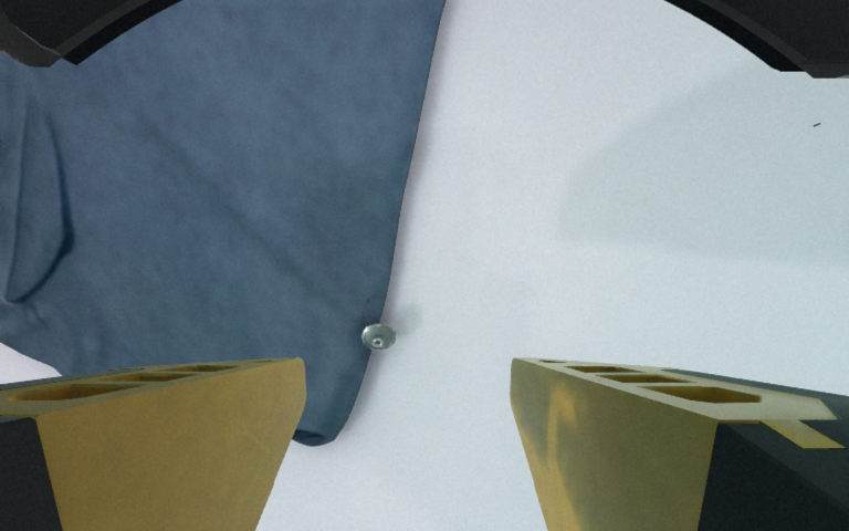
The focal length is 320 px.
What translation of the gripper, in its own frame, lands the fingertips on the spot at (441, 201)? right: 0.6 inches, up: 1.9 inches and forward: 3.8 inches
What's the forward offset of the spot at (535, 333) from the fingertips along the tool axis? ~3.1 inches
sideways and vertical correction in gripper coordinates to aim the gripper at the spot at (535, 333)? right: 2.5 inches and down: 0.8 inches
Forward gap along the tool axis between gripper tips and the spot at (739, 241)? ~2.6 inches
